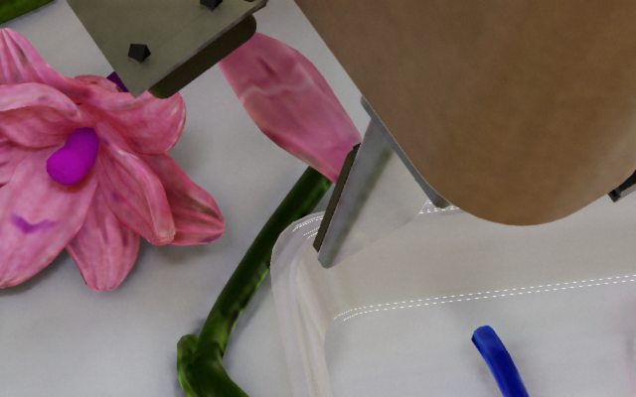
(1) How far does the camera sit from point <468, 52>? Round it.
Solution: 40 cm
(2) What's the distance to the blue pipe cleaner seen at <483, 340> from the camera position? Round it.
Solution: 68 cm
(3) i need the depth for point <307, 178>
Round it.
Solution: 70 cm
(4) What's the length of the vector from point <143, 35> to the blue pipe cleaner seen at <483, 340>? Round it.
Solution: 26 cm
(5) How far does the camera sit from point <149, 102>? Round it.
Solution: 66 cm
